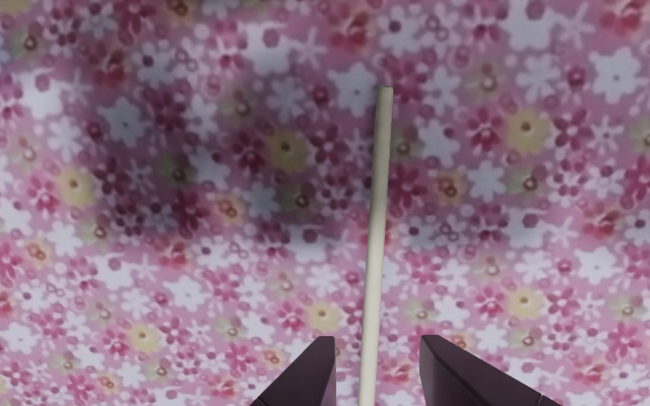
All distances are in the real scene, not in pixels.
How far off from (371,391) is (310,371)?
9.6 cm

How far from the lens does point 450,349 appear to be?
0.304 ft

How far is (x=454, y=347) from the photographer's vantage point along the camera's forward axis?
9.4 centimetres

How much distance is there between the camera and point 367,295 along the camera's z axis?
151 millimetres

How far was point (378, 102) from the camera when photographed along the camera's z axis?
126 mm

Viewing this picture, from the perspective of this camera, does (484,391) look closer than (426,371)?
Yes

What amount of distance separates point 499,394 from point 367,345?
0.090m

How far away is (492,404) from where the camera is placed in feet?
0.224

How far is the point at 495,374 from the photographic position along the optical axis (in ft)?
0.262

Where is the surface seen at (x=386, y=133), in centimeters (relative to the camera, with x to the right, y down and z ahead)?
(1.8, -2.0, 12.8)

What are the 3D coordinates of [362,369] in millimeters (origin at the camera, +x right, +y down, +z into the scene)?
(14, 62, 164)

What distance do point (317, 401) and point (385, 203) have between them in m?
0.077

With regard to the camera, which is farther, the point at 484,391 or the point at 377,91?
the point at 377,91

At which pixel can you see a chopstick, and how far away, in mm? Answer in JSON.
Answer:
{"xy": [376, 288], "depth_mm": 149}

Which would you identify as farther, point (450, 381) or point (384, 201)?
point (384, 201)

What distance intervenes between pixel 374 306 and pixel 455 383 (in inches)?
2.83

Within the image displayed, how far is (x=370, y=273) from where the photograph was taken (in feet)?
0.481

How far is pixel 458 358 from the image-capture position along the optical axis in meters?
0.087
